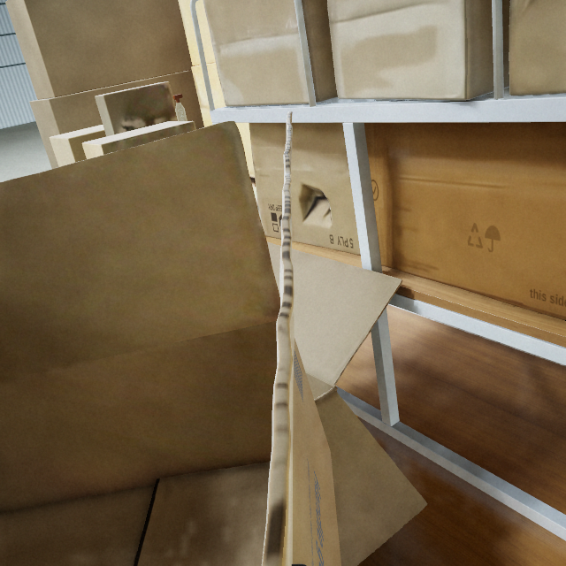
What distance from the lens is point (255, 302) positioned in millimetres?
518

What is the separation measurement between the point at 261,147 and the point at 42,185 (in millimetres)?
749

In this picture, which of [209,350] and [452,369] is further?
[452,369]

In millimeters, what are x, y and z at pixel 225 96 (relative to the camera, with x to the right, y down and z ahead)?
(-120, -391, 1187)

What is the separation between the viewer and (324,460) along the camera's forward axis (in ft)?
1.700

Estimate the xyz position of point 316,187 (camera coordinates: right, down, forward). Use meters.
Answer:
(0.065, -0.189, 1.116)

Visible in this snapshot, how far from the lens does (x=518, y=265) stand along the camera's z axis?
0.781 meters

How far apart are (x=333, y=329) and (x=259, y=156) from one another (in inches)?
18.64

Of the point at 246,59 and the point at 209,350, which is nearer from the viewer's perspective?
the point at 209,350

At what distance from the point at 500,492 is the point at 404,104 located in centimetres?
63.2

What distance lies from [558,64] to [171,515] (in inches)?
24.42

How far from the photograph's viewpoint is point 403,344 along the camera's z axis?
1436 millimetres

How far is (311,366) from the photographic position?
0.919 metres

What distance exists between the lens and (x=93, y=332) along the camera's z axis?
53.6 centimetres

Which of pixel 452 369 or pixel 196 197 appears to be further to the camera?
pixel 452 369

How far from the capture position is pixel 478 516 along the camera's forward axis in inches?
35.96

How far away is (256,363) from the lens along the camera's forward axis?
0.540 m
